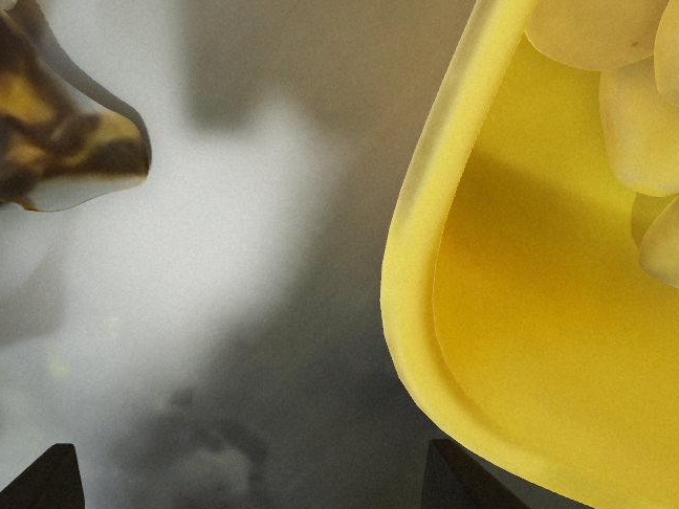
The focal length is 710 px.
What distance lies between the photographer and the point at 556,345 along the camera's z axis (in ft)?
0.582

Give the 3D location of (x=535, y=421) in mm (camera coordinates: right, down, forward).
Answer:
(37, 32, 142)

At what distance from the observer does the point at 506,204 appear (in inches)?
8.21

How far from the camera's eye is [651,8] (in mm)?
163

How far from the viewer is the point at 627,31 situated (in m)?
0.166

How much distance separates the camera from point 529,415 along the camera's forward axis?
143 millimetres

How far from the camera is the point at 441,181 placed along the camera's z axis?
109 millimetres

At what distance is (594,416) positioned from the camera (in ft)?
0.517

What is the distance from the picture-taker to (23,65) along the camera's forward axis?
17.6 cm

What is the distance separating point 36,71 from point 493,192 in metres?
0.128

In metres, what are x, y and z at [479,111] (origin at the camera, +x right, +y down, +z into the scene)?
(0.019, -0.020, 0.106)

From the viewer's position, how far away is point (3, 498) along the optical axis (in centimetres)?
8.1

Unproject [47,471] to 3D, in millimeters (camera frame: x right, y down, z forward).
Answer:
(-38, 29, 89)
